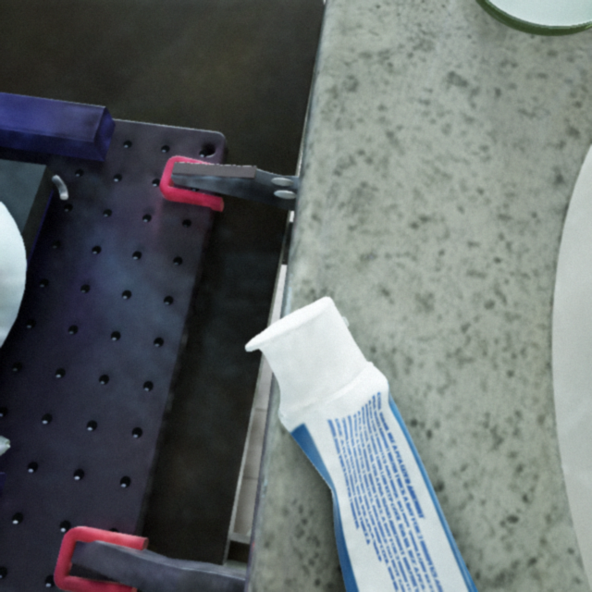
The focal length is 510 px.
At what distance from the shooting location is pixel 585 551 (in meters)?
0.26

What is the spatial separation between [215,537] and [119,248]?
0.565ft

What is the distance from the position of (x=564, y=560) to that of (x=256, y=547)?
0.327ft

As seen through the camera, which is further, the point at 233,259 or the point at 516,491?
the point at 233,259

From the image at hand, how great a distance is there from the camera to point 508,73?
0.749ft

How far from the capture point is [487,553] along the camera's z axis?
16.5 centimetres

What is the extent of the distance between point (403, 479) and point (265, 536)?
0.167 ft

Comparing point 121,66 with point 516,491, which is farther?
point 121,66

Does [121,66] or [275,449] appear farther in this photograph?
[121,66]

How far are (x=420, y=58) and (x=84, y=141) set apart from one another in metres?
0.20

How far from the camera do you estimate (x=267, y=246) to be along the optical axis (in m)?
0.32

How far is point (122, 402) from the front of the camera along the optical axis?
278 millimetres

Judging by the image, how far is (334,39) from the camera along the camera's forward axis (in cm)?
23.5

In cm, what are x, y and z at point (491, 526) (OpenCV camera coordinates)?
(6.4, 7.6, 16.8)

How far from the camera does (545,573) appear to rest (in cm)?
16.3

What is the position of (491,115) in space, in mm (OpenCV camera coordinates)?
(84, -78, 221)

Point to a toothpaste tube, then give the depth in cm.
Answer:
(350, 441), 15.1 cm

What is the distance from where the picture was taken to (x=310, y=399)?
14.9cm
